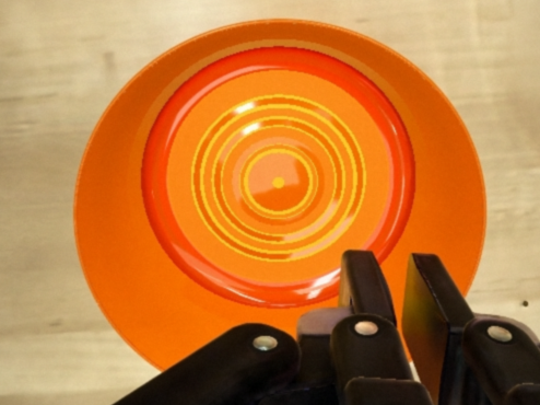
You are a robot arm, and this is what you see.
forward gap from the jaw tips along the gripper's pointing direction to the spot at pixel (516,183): 7.9cm
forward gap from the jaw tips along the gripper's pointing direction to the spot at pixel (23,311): 8.0cm
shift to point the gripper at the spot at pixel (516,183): right: 6.1cm, up: 0.1cm
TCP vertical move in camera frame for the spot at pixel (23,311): down
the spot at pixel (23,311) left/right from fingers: left: 12.3cm
